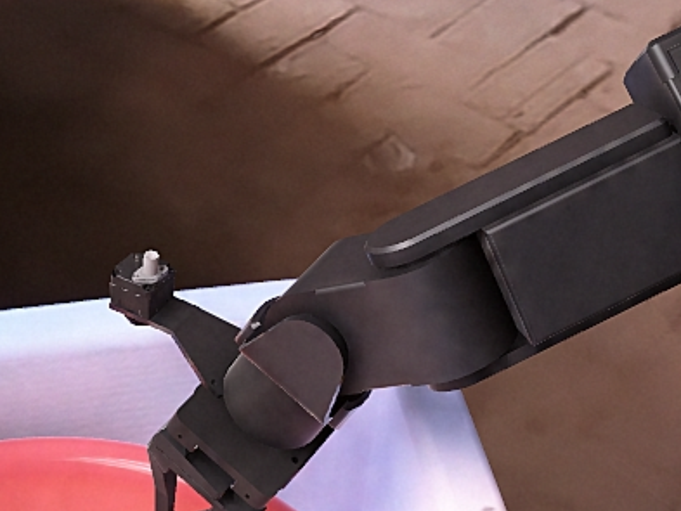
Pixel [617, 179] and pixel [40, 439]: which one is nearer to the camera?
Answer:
pixel [617, 179]
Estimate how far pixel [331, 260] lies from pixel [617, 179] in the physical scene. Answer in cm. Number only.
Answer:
14.6
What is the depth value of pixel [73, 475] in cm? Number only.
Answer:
103.1
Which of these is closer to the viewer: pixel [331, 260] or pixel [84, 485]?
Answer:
pixel [331, 260]
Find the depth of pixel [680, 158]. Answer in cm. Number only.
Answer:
83.8
